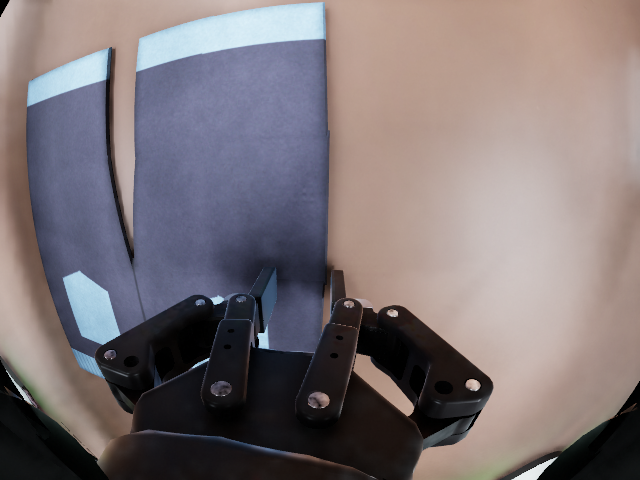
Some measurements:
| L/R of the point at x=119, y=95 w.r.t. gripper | left |
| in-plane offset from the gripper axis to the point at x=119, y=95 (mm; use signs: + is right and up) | [-124, +124] |
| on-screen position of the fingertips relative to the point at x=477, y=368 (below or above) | above |
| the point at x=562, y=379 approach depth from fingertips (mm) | 5 |
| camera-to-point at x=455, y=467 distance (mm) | 253 |
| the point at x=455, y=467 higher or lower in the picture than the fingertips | lower |
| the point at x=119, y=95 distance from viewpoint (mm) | 140 |
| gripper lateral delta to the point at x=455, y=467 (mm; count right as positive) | +182 |
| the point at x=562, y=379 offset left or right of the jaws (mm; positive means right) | +267 |
